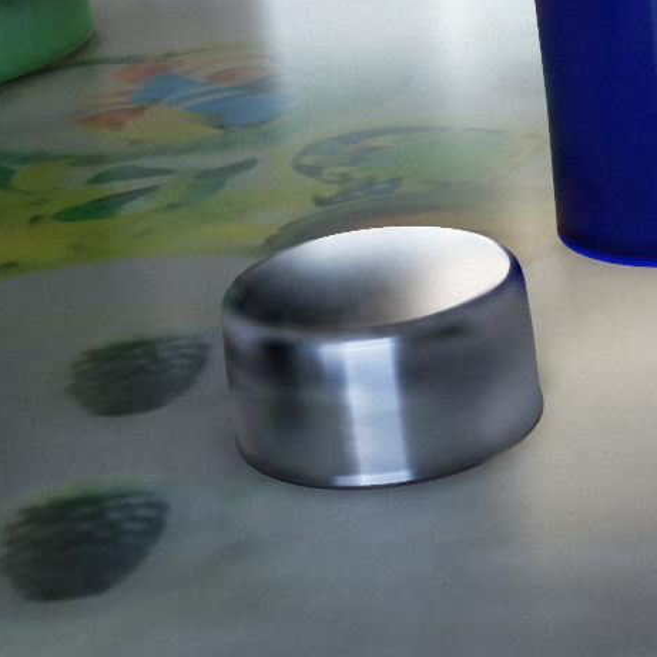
Measured across, the silver bottle cap comes to 0.067 metres.
As for the silver bottle cap and the blue drink container, the farther away is the blue drink container.
